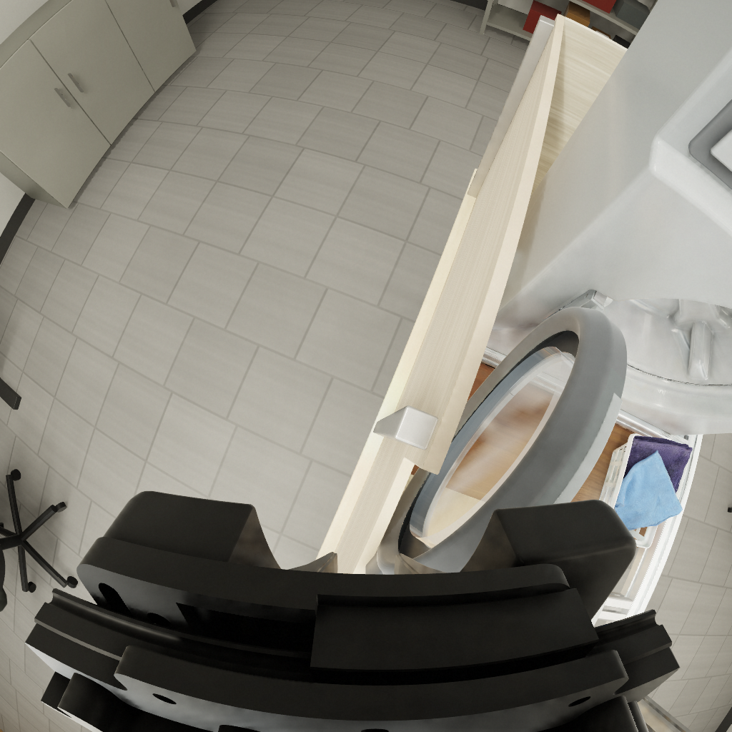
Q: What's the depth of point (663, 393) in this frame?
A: In this image, the depth of point (663, 393) is roughly 38 cm.
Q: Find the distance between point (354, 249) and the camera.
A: Point (354, 249) lies at roughly 145 cm from the camera.
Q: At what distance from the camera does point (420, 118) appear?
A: The image puts point (420, 118) at a depth of 158 cm.
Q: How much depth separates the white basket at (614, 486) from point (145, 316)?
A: Taking the white basket at (614, 486) as the reference, point (145, 316) is farther away by 97 cm.
